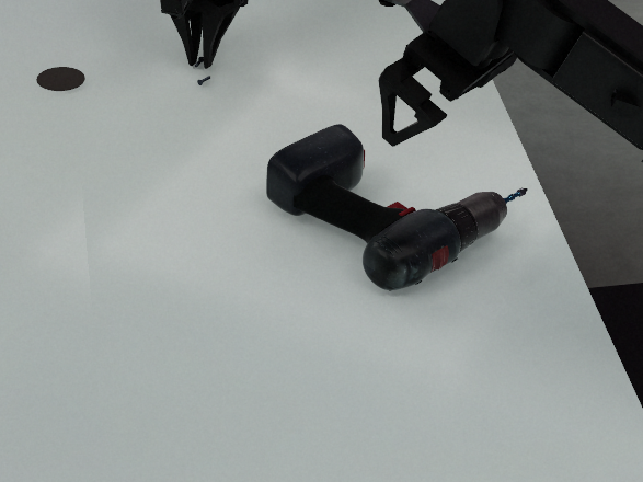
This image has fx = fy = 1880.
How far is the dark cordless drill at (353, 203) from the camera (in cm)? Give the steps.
True span ≈ 21.9 cm
Opposite edges: (267, 173), (470, 244)
Apparent span = √((470 - 267)² + (244 - 173)²) = 215 px
Depth = focal length × true span / apparent span = 1880 × 21.9 / 215 = 191.5 cm
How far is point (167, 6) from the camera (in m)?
2.020
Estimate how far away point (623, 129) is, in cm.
161.3
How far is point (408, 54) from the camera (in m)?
1.670
